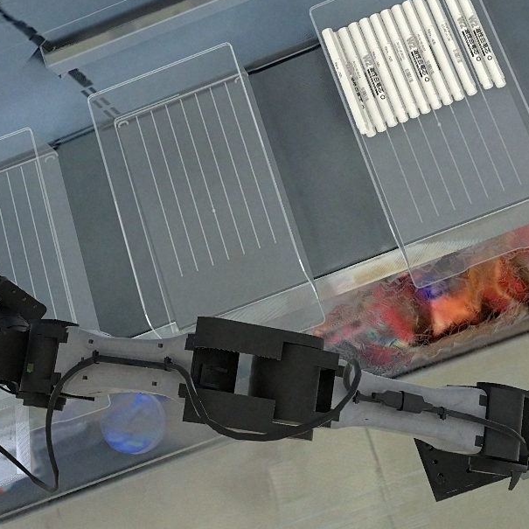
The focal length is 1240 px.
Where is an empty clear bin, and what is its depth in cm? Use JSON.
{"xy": [212, 198], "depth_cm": 149.2}
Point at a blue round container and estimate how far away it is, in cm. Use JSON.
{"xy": [139, 430], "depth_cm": 193.9}
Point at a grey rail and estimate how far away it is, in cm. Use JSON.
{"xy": [129, 38], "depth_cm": 131.3}
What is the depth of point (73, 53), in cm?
131.5
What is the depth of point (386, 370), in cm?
192.9
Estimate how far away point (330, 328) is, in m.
1.930
